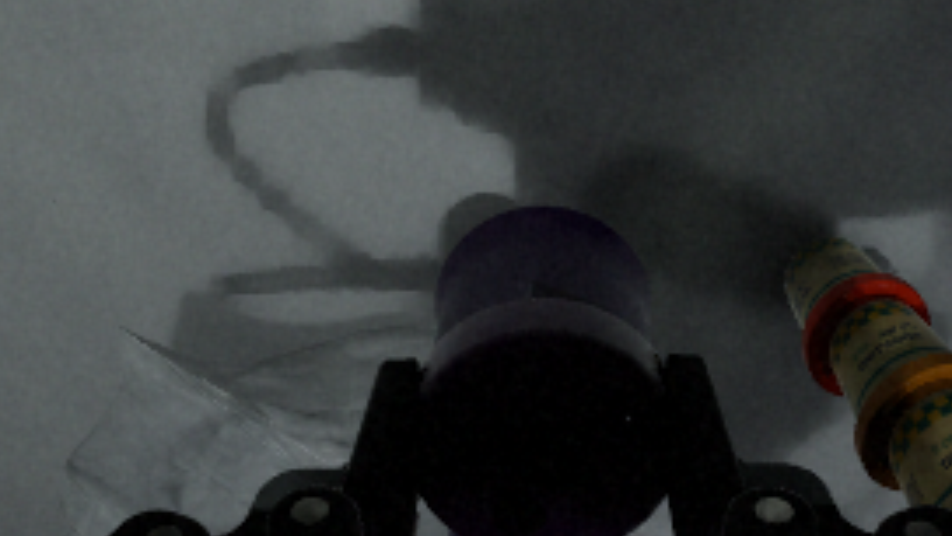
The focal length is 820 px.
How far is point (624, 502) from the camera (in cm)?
12.6
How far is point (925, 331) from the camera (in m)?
0.25
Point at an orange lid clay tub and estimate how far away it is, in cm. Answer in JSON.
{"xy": [859, 355], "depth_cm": 25.9}
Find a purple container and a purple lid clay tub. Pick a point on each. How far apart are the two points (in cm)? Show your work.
Purple container: pixel (488, 271), depth ≈ 14.9 cm
Purple lid clay tub: pixel (946, 457), depth ≈ 20.5 cm
Offset across the image ≈ 13.2 cm
Depth offset = 20.5 − 14.9 = 5.6 cm
Straight-line distance = √(offset across the image² + depth offset²) = √(13.2² + 5.6²) = 14.3 cm
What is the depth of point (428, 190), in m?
0.32
